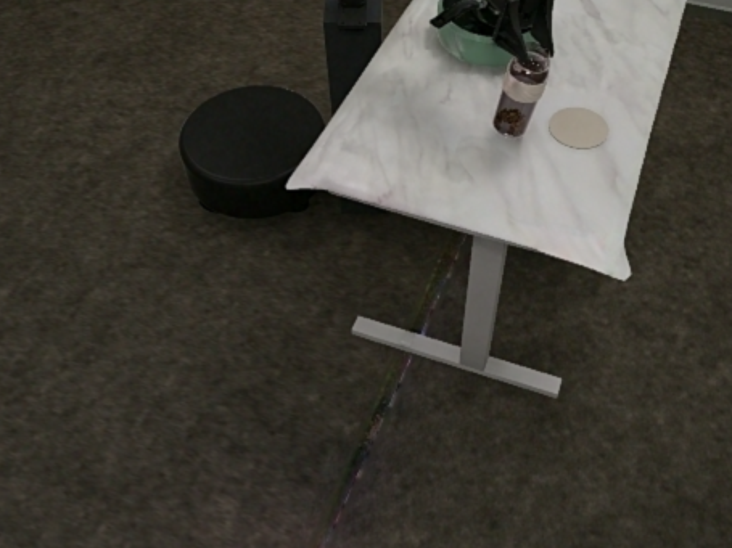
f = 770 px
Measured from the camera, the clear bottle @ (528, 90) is 1.44 meters away.
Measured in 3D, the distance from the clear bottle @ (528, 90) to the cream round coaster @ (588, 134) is 0.22 meters.
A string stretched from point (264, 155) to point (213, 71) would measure 0.74 meters.
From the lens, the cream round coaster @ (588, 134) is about 1.58 meters away.
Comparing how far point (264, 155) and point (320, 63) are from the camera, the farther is point (320, 63).
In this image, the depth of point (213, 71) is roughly 2.86 meters.
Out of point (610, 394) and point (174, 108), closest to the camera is point (610, 394).
